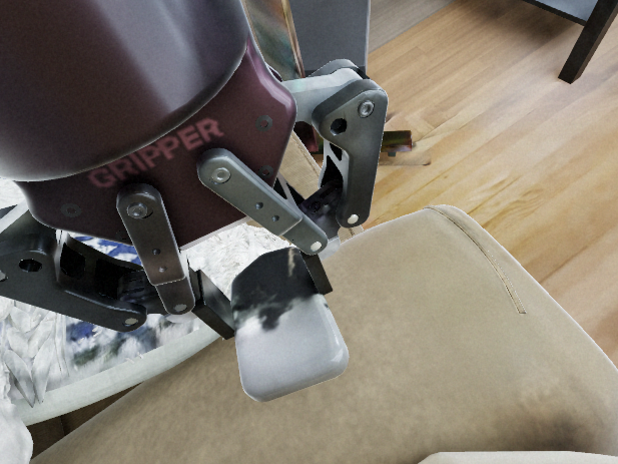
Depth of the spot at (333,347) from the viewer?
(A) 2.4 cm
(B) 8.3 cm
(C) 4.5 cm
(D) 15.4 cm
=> (D)
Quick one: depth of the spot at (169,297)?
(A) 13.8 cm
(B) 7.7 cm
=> (A)
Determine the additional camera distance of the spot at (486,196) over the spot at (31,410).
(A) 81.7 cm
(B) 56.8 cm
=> (A)
